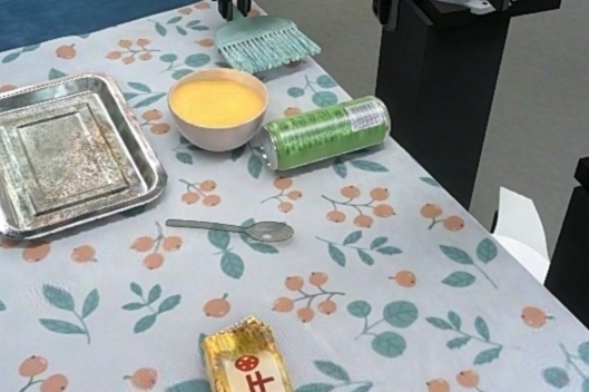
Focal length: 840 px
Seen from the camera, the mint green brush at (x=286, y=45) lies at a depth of 1.11 m.
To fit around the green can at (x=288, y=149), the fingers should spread 0.06 m.
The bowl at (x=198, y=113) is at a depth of 0.97 m.
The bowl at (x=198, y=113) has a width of 0.11 m.
